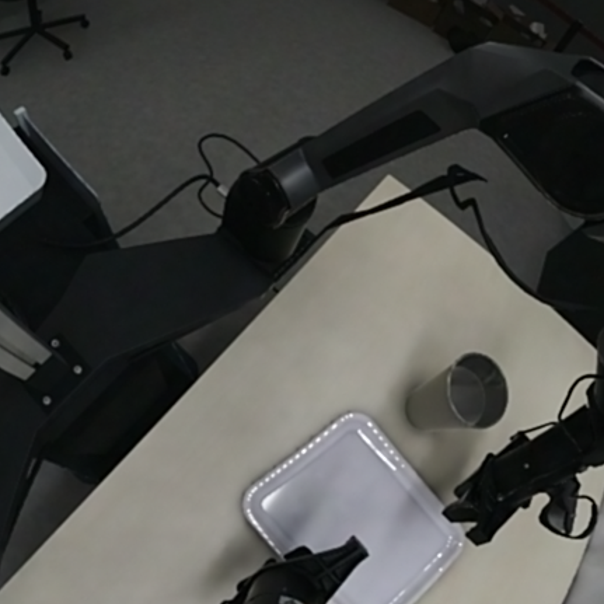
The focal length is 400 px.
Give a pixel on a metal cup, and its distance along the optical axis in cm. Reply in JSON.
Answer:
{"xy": [464, 400], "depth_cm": 43.7}

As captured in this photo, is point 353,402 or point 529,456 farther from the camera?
point 353,402

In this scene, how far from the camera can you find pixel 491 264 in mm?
658

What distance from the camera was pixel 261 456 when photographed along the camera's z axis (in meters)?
0.442

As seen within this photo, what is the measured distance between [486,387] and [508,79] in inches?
14.82

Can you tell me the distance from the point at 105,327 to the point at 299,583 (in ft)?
1.063

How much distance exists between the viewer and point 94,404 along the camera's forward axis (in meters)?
0.627

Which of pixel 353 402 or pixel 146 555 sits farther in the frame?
pixel 353 402

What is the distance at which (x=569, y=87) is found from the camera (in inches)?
5.08

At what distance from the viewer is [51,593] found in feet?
1.001

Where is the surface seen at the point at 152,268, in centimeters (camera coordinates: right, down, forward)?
(-17.8, -3.7, 44.8)

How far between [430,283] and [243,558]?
471 mm

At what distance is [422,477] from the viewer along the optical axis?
0.475 metres

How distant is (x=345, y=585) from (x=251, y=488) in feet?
0.559

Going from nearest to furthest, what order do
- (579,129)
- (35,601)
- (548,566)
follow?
(579,129) → (35,601) → (548,566)

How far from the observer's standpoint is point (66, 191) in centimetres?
49.2

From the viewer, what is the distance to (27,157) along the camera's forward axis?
1.431 feet

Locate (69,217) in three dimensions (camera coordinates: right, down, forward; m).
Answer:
(-0.313, -0.104, 0.462)
